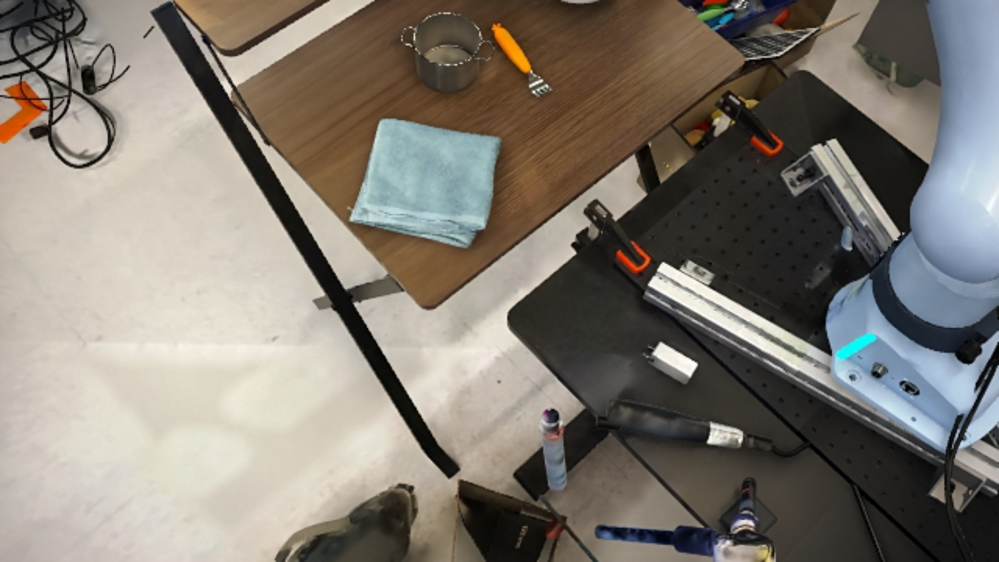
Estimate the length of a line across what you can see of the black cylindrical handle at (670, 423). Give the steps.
True span ≈ 19.8 cm
Opposite edges: (606, 413), (772, 439)
Apparent span = sqrt((772 - 606)^2 + (439 - 413)^2) = 168 px
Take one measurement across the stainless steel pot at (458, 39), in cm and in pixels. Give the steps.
True span ≈ 11.2 cm
Opposite edges: (432, 15), (468, 87)
Apparent span = sqrt((468 - 432)^2 + (87 - 15)^2) = 80 px
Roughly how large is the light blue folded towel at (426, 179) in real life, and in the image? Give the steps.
True span ≈ 17.6 cm
Opposite edges: (366, 166), (493, 195)
Apparent span = sqrt((493 - 366)^2 + (195 - 166)^2) = 130 px
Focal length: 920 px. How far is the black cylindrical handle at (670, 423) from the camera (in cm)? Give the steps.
Depth = focal length * true span / apparent span = 920 * 19.8 / 168 = 108.4 cm
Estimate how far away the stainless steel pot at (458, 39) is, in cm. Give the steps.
Depth = focal length * true span / apparent span = 920 * 11.2 / 80 = 128.8 cm
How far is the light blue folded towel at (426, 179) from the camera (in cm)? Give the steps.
Depth = focal length * true span / apparent span = 920 * 17.6 / 130 = 124.6 cm
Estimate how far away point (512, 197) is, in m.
1.25
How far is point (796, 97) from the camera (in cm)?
131.1
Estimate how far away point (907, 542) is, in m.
1.04
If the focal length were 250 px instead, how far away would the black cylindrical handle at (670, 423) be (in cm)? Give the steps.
Depth = focal length * true span / apparent span = 250 * 19.8 / 168 = 29.5 cm
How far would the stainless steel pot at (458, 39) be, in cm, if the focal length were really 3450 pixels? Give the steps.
Depth = focal length * true span / apparent span = 3450 * 11.2 / 80 = 483.0 cm
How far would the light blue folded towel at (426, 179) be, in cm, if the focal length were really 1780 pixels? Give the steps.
Depth = focal length * true span / apparent span = 1780 * 17.6 / 130 = 241.0 cm
